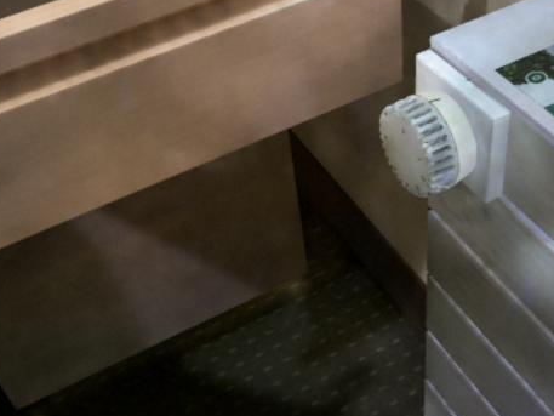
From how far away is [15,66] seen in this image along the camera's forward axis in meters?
0.46

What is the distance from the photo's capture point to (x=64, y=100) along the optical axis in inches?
19.07

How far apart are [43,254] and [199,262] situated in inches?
7.30

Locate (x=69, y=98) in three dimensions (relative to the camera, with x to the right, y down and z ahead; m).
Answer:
(-0.119, -0.063, 0.485)

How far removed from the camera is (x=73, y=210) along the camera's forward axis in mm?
536

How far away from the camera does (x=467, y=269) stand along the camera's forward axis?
0.58 meters

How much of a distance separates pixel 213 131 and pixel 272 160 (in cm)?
37.0

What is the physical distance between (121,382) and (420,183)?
2.270 ft

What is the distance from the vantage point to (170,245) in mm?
926

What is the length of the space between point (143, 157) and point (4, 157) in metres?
0.09

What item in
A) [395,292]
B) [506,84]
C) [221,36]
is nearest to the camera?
[506,84]

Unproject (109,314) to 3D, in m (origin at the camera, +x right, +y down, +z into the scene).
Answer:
(-0.188, 0.120, 0.948)

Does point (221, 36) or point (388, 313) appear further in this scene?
point (388, 313)

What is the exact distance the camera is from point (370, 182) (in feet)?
3.34

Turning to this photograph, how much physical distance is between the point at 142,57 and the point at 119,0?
0.133ft

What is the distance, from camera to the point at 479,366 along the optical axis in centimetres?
63.4

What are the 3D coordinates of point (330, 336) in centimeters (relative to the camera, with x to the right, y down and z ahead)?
(6.9, 16.7, 108.4)

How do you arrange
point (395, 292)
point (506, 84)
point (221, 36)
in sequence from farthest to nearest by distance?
point (395, 292), point (221, 36), point (506, 84)

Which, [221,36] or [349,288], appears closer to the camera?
[221,36]

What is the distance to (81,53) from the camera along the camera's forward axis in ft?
1.59

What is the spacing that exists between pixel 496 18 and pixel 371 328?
0.64 meters

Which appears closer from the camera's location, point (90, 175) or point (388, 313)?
point (90, 175)

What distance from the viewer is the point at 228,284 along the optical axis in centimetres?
101.1
